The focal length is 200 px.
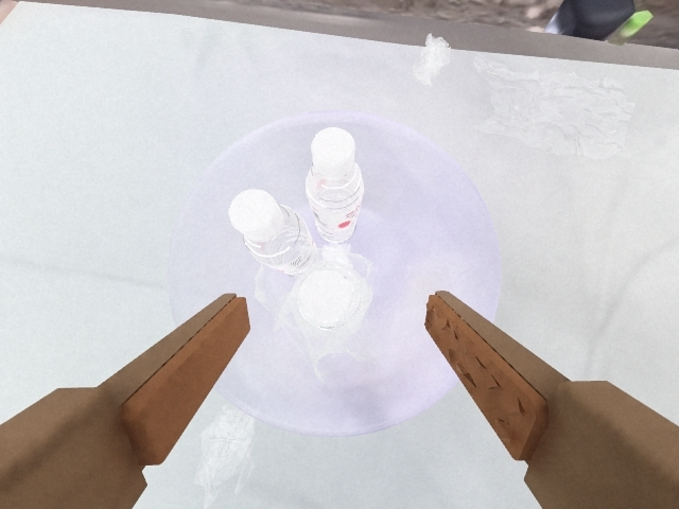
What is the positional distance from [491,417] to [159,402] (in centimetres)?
5.7

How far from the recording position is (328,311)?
0.12 meters

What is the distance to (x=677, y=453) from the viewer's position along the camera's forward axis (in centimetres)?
2.0

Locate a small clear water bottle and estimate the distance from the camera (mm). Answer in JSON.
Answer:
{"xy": [334, 211], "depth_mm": 195}

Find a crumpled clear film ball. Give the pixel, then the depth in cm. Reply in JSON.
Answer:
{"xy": [215, 466], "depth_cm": 20.8}

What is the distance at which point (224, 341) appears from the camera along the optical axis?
0.163ft

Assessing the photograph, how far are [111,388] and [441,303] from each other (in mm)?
70

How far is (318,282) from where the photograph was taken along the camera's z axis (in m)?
0.13

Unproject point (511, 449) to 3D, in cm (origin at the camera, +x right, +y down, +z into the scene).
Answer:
(2.8, 3.2, 3.3)

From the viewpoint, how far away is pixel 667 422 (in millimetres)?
22

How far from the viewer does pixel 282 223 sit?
153 mm

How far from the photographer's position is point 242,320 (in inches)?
2.33

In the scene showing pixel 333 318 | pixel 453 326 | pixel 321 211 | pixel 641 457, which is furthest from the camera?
pixel 321 211

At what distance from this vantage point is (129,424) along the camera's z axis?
2.9 cm

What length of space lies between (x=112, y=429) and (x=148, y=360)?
11mm

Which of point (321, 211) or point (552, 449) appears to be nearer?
point (552, 449)

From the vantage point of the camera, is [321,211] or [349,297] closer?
[349,297]

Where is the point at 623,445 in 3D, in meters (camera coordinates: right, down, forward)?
(0.030, 0.020, 0.021)
